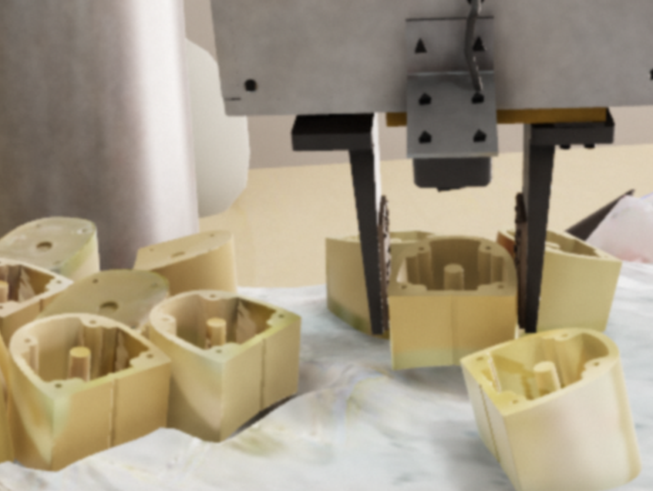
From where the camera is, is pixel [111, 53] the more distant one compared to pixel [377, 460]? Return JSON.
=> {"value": true}
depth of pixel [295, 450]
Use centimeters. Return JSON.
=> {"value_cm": 35.4}
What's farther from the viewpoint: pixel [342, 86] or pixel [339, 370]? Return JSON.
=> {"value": "pixel [339, 370]"}
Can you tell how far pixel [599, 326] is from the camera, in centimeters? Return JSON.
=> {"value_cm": 44.6}
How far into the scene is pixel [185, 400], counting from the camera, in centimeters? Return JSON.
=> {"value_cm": 36.5}
